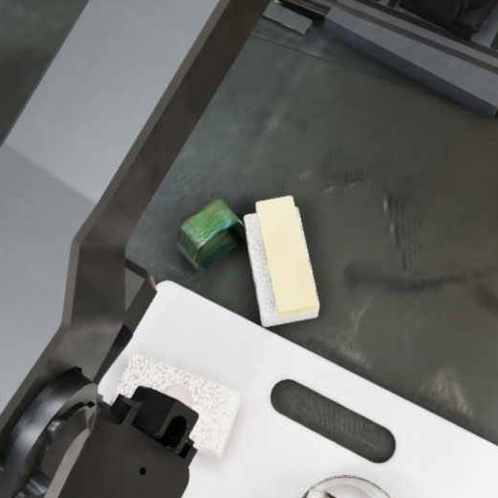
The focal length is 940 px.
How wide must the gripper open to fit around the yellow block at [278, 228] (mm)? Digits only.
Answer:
25
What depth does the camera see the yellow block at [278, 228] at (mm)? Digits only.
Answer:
598
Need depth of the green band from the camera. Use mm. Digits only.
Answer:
588
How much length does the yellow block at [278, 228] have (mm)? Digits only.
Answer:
77
